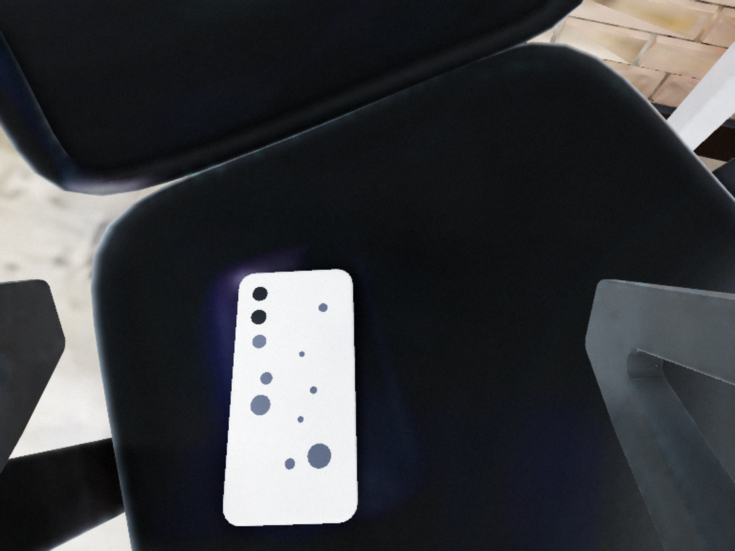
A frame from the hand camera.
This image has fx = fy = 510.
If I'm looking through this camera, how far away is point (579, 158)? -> 39.8 centimeters.
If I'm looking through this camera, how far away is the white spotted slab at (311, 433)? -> 31.6 centimeters.
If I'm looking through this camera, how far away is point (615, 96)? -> 42.1 centimeters.
